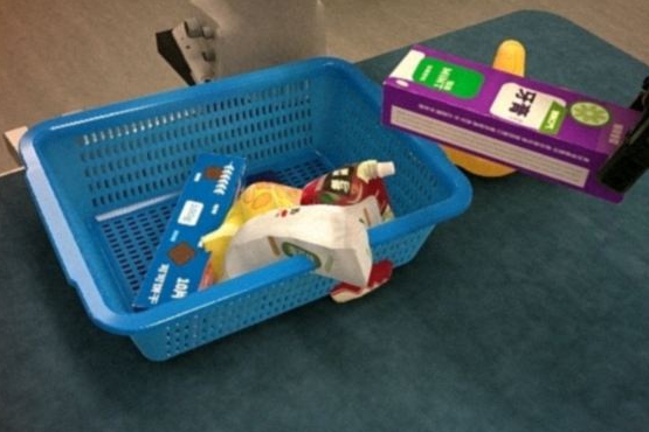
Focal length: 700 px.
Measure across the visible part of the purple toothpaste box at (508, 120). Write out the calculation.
True size ≈ 6.5 cm
Edge pixels: (496, 163), (522, 77)
Apparent size = √((522 - 496)² + (163 - 77)²) = 90 px
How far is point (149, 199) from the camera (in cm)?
72.7
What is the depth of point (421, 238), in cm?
66.8
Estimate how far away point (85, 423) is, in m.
0.56
